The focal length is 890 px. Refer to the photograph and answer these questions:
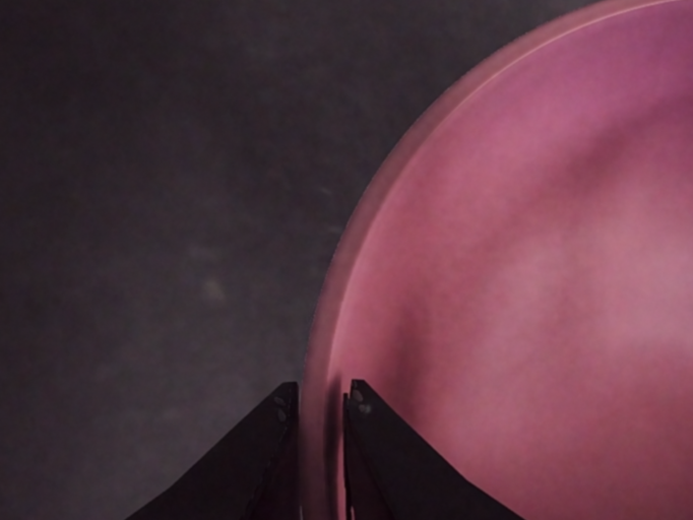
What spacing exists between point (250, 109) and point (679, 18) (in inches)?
7.33

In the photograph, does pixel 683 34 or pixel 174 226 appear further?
pixel 174 226

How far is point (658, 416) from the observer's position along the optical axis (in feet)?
0.63

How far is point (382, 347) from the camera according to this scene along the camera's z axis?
158mm

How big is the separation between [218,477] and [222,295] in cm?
19.7

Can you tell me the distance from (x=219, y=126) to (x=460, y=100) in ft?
0.59

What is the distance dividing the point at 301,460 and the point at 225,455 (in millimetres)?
14

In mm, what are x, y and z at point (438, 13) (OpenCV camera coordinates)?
(36, -97, 353)

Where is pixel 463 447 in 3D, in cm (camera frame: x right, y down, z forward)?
(2.4, 3.8, 18.0)

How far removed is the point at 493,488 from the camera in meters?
0.18

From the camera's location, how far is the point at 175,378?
283mm

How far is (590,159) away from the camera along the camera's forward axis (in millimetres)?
175

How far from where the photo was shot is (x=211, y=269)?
0.29m

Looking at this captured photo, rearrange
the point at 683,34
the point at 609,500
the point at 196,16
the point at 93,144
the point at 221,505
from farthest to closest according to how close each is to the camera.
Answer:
the point at 196,16
the point at 93,144
the point at 609,500
the point at 683,34
the point at 221,505

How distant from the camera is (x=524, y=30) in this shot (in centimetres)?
37.3

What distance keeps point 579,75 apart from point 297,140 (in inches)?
6.83

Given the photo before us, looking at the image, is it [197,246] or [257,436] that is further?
[197,246]

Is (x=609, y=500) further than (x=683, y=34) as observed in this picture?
Yes

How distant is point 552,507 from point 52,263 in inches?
6.54

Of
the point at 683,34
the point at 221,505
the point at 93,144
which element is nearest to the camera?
the point at 221,505

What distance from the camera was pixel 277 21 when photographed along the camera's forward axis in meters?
0.32

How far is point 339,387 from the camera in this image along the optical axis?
0.445ft

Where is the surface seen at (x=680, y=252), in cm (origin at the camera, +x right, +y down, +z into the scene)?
(7.1, -0.2, 19.0)
